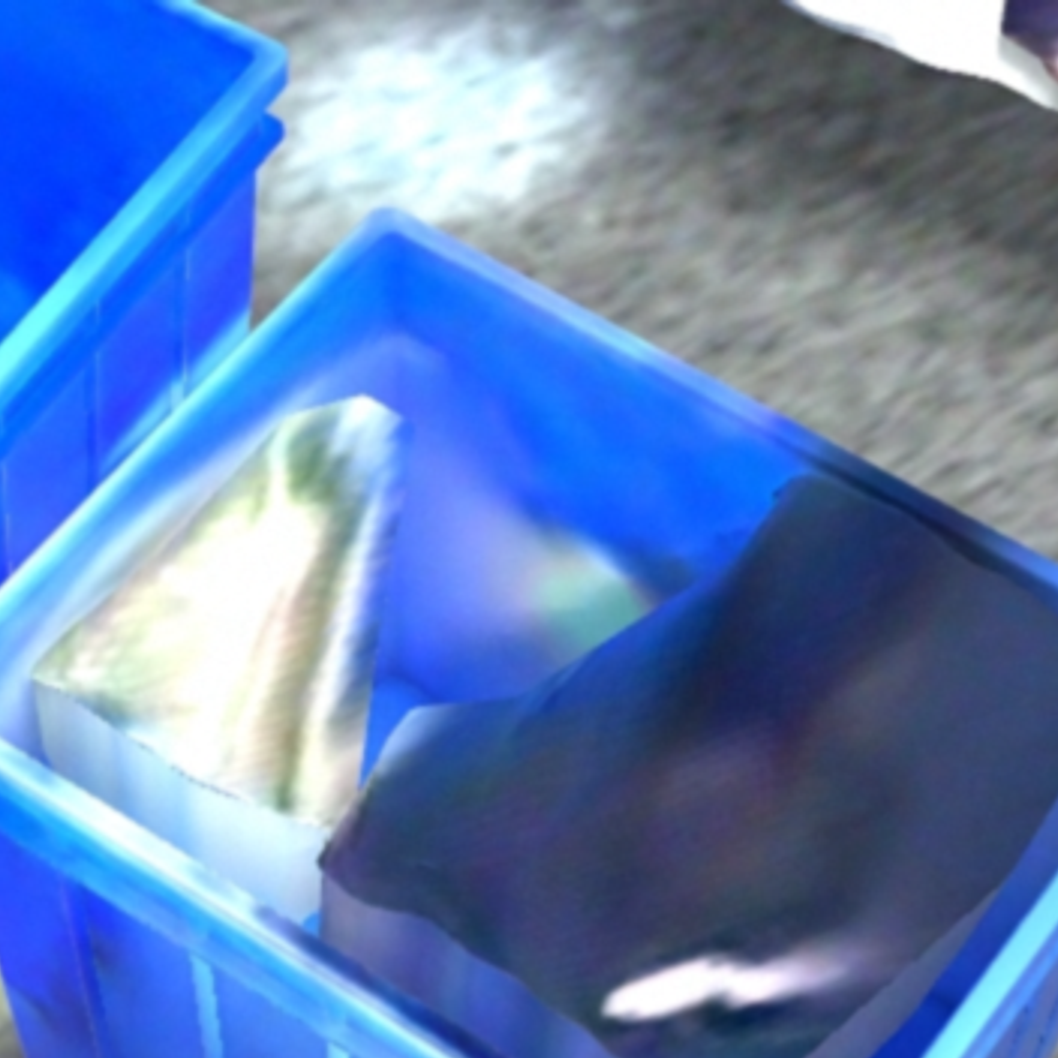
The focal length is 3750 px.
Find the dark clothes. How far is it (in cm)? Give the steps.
Position in the image: (602, 834)
Edge pixels: (544, 681), (961, 949)
Size in pixels = √((961 - 544)² + (949 - 681)²) = 496 px
Physical size ≈ 32.7 cm
Depth = focal length · physical size / size in pixels = 3750 · 32.7 / 496 = 247.2 cm
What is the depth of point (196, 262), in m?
2.894
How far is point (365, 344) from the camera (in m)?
2.784
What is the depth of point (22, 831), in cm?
250.5
